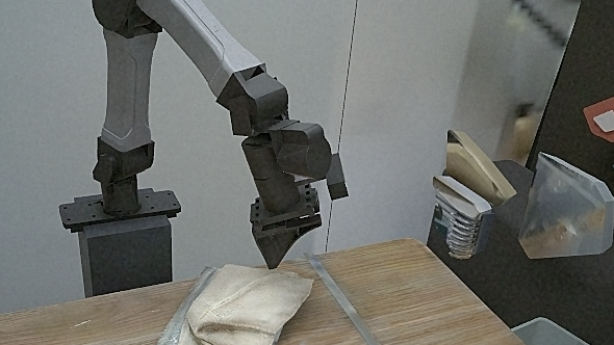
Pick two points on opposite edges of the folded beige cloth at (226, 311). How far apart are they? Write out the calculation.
Real size ≈ 13.1 cm
Edges: (191, 303), (281, 326)
Apparent size = √((281 − 191)² + (326 − 303)²) = 93 px
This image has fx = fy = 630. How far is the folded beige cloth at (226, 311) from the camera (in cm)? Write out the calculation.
Distance from the camera = focal length × real size ÷ apparent size = 630 × 13.1 ÷ 93 = 88.7 cm
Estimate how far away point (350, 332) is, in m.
0.926
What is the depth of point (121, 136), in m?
1.007
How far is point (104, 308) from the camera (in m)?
0.908
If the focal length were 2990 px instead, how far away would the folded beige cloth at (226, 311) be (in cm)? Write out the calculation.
Distance from the camera = focal length × real size ÷ apparent size = 2990 × 13.1 ÷ 93 = 421.2 cm
